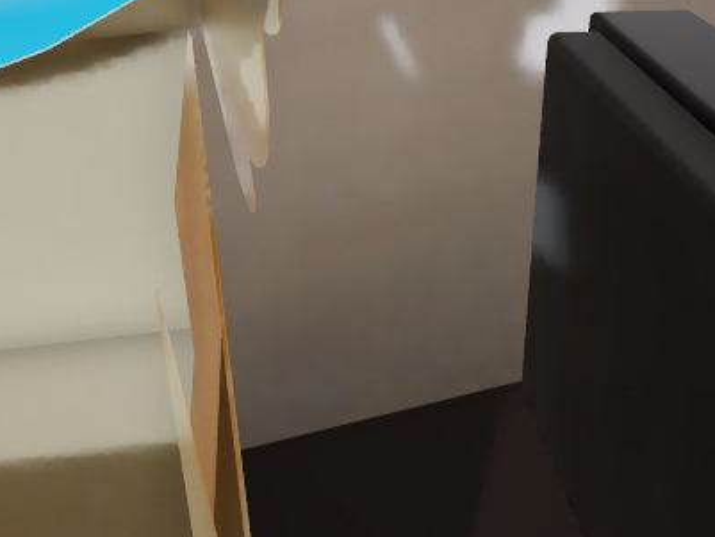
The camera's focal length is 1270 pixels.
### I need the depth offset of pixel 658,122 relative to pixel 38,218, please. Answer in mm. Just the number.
-138

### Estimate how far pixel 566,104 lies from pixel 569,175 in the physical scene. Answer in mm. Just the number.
4

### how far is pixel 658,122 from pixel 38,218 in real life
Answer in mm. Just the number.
153

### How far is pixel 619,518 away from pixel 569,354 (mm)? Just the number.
12

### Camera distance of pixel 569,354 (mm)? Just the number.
79

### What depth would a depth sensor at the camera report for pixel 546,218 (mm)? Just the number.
83

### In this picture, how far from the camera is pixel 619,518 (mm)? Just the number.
70

